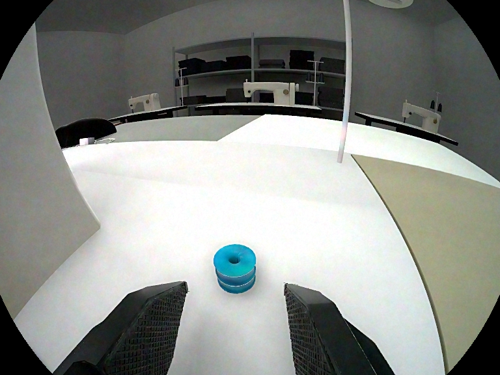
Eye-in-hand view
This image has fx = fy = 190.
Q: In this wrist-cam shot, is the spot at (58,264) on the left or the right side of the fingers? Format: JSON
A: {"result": "left"}
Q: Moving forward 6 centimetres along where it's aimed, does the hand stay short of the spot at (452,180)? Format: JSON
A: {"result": true}
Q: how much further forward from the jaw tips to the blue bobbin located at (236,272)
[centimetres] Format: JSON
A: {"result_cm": 1.1}
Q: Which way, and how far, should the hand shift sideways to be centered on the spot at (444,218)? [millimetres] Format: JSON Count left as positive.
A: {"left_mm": -217}
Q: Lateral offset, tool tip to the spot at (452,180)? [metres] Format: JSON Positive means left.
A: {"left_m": -0.394}
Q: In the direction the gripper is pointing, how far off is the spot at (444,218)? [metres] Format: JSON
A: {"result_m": 0.056}
